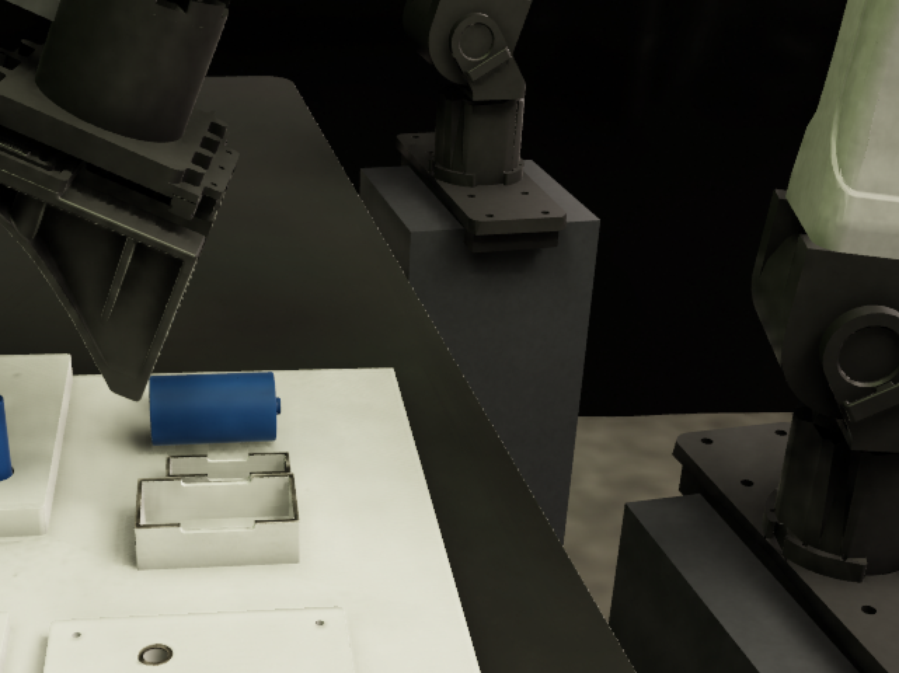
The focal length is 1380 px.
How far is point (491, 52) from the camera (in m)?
0.924
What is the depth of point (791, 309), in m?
0.506
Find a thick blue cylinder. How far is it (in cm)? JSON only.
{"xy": [208, 411], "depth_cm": 63.4}
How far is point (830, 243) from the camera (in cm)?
49.5
